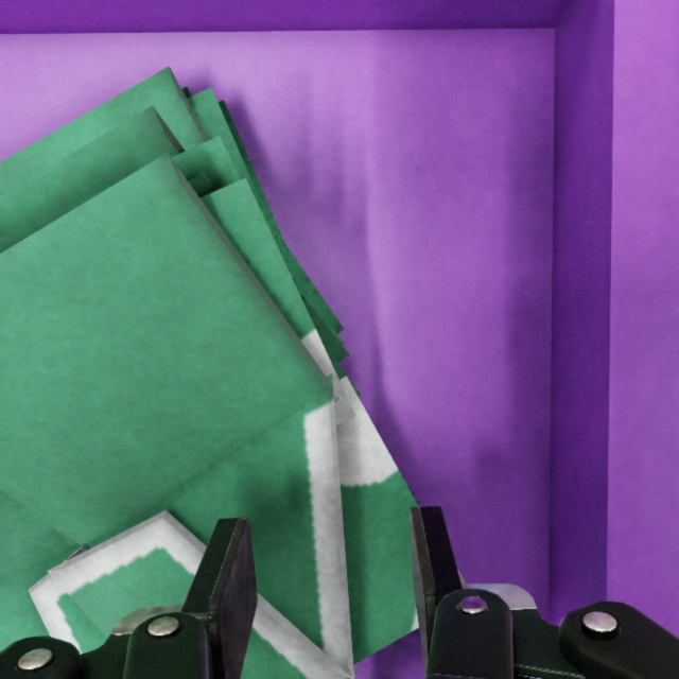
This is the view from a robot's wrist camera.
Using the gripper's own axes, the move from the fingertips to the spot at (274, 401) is 16 mm to the left, 26 mm up and 32 mm forward.
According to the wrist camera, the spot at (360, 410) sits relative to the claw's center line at 16 mm up.
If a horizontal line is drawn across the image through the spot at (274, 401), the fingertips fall below it.
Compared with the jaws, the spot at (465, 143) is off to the right.
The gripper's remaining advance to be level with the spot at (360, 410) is 56 mm.
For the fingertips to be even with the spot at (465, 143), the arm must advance 93 mm.
